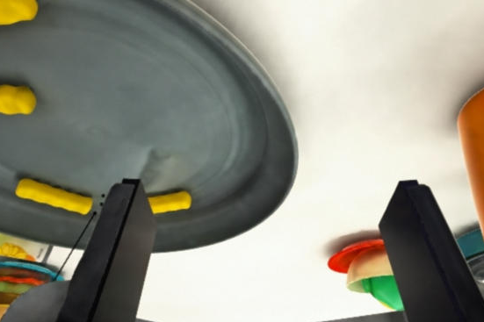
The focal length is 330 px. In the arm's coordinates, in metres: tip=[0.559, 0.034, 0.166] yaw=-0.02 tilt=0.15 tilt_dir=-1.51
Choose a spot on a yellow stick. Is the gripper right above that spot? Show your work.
Yellow stick: pixel (172, 202)
Going straight down, the gripper lands at: (261, 9)
Error right in the image ≈ -0.068 m
Error up in the image ≈ -0.148 m
Image right, in the arm's axes = (cos(yaw), sin(yaw)) = (cos(-0.02), sin(-0.02)) = (1.000, -0.020)
Image up, in the arm's axes = (-sin(yaw), cos(yaw)) = (0.020, 1.000)
Move = error right × image right + error up × image up = -0.068 × (1.000, -0.020) + (-0.148) × (0.020, 1.000) = (-0.071, -0.147) m
Target = tip + move = (0.559, 0.034) + (-0.071, -0.147) = (0.488, -0.113) m
Distance to move = √((-0.071)² + (-0.147)²) = 0.163 m
Lined up (within 0.02 m)? 0.163 ≥ 0.02, so no
